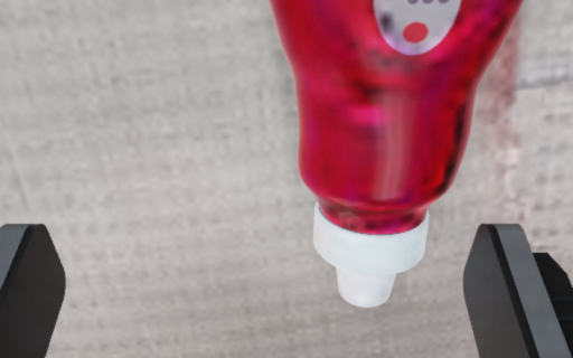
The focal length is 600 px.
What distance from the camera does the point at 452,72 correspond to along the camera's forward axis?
154 mm

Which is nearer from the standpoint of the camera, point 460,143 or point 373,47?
point 373,47

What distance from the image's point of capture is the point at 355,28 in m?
0.145

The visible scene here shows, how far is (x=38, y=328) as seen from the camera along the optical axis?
11.5cm

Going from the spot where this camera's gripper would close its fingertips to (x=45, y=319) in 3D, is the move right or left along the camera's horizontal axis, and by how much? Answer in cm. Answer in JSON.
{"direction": "left", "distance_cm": 4.3}

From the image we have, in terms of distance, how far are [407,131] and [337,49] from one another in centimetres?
3.0

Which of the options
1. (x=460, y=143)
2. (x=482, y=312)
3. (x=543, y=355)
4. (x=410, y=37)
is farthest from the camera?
(x=460, y=143)

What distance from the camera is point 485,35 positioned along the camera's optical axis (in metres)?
0.151

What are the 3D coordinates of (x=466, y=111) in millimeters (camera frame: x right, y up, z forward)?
(50, 19, 166)

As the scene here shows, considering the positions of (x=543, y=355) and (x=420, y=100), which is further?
(x=420, y=100)

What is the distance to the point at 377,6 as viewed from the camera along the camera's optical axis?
14.3 cm

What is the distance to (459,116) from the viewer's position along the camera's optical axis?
0.165 m

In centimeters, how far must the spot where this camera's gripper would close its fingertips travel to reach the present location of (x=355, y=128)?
4.8

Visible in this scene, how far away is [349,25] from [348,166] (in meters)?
0.040

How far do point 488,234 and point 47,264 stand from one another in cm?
8.6

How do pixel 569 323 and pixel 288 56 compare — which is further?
pixel 288 56

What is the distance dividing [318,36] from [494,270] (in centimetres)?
7.2

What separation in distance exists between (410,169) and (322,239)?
40 mm

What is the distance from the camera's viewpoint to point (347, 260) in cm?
18.4

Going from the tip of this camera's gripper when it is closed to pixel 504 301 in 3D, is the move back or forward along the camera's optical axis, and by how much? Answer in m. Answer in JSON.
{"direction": "back", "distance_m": 0.023}

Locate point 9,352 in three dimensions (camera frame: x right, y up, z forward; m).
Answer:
(-0.047, -0.030, 0.103)

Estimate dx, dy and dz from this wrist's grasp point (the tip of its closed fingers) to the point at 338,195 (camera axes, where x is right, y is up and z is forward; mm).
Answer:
(20, 6, 44)

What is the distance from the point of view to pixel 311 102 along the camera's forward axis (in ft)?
0.540

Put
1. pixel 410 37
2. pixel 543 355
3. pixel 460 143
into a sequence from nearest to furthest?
pixel 543 355, pixel 410 37, pixel 460 143

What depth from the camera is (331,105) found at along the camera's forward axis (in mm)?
160

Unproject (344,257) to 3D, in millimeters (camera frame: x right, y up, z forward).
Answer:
(18, -24, 185)
